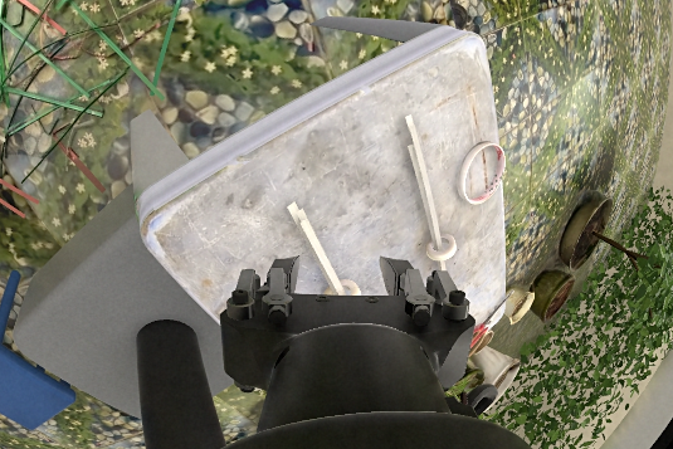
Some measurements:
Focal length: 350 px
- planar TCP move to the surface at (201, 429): Left: 18.9 cm, down: 32.1 cm.
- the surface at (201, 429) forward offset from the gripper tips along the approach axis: 14.5 cm.
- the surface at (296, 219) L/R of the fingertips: Left.
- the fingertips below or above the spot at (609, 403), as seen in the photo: Above.
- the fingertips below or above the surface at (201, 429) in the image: Above.
